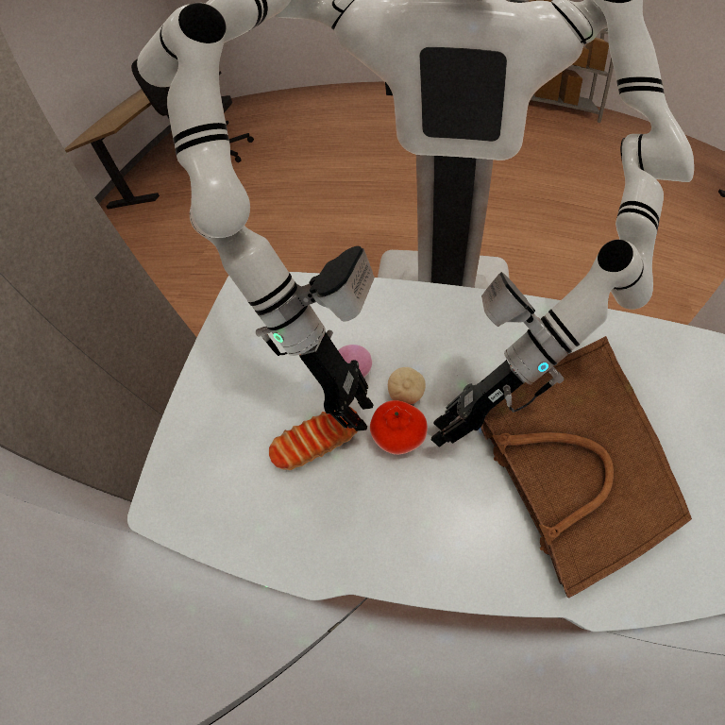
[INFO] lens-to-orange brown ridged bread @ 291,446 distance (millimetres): 549
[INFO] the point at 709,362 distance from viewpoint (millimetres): 550
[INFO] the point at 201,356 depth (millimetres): 697
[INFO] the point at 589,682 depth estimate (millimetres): 179
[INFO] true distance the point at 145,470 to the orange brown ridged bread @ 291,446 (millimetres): 299
